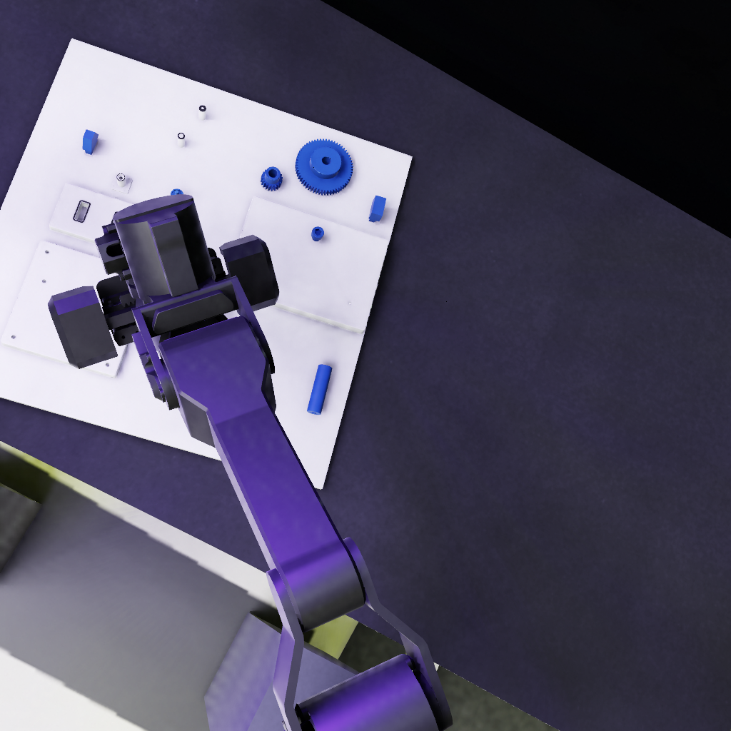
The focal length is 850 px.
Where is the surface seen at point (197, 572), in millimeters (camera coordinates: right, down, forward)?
(-265, 326, 1345)

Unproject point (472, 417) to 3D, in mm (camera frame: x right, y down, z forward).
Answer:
(114, 55, 903)

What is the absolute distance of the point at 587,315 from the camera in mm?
959

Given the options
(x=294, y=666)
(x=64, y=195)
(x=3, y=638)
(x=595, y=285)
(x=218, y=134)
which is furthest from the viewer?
(x=3, y=638)

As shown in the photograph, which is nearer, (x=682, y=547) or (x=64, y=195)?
(x=64, y=195)

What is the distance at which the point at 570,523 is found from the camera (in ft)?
2.950

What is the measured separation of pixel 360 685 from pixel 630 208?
0.723 m

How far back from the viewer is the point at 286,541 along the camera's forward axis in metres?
0.462

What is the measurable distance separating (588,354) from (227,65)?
51.1 centimetres

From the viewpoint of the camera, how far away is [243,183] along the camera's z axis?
90.3 centimetres

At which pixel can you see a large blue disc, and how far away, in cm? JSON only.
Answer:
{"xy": [328, 165], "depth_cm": 90.5}

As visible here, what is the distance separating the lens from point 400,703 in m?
0.448

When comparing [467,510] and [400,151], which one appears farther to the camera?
[400,151]

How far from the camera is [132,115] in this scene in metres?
0.894

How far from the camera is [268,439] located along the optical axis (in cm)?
51.3

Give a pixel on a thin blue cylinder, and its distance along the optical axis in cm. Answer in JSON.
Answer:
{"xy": [324, 380], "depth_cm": 85.7}

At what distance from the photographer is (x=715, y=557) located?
925mm

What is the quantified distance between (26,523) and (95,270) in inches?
23.40

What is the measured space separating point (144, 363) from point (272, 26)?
54.7cm
